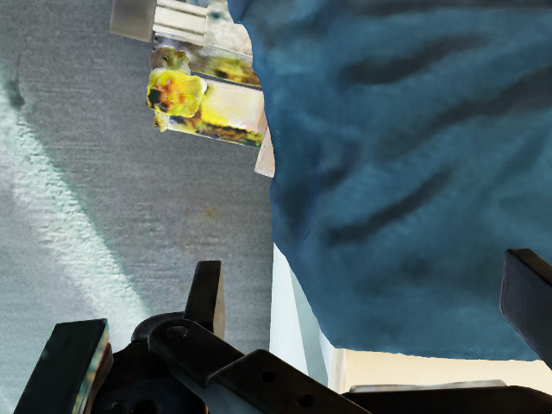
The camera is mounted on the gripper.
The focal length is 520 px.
Say the depth of the spot at (x=289, y=296). Give it in centimeters. Use a full sentence.
From the viewpoint of this photo, the spot at (x=289, y=296) is 63.8 cm away.
depth check: the spot at (x=337, y=183) vs the spot at (x=24, y=89), which is farther
Use a full sentence.
Depth comparison of the spot at (x=337, y=183) and the spot at (x=24, y=89): the farther is the spot at (x=24, y=89).
Let me know the depth of the spot at (x=72, y=284). Give it in centimeters. Use a full sentence.
The spot at (x=72, y=284) has a depth from the camera of 101.4 cm.
Which is further into the scene, the spot at (x=450, y=154) or the spot at (x=43, y=40)? Use a full sentence.
Between the spot at (x=450, y=154) and the spot at (x=43, y=40), the greater distance from the camera belongs to the spot at (x=43, y=40).
How much distance separates the camera from the spot at (x=431, y=126)? Give it in centimeters. Use a full sentence.
The spot at (x=431, y=126) appears at a camera distance of 21.2 cm.
Roughly how far is the spot at (x=289, y=296) from the spot at (x=431, y=126) in the actual scene? Give it in centimeters. Use a full sentence.
Going straight from the spot at (x=289, y=296) to the spot at (x=431, y=126) covers 45.2 cm.
